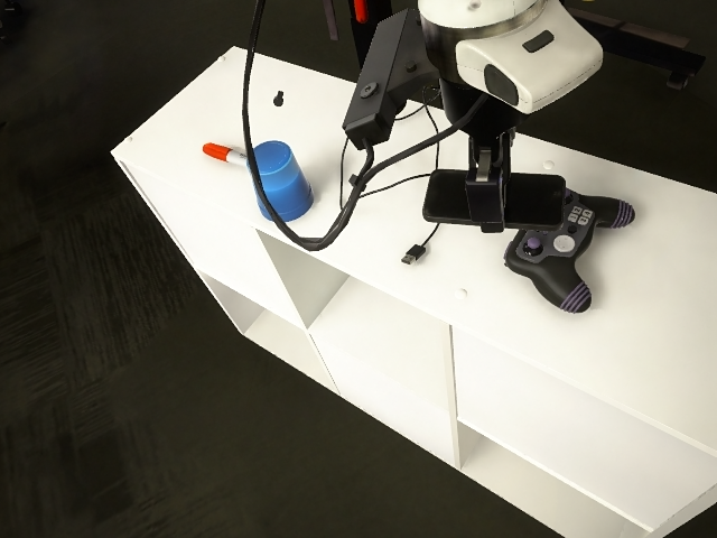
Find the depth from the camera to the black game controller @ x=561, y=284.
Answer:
0.56 metres
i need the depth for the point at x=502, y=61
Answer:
0.36 metres
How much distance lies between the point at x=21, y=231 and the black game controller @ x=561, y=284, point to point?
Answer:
1.70 metres
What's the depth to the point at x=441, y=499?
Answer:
1.07 metres
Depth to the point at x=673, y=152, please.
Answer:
1.46 metres
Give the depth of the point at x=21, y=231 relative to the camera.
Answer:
1.71 metres
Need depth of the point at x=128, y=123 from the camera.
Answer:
1.94 metres
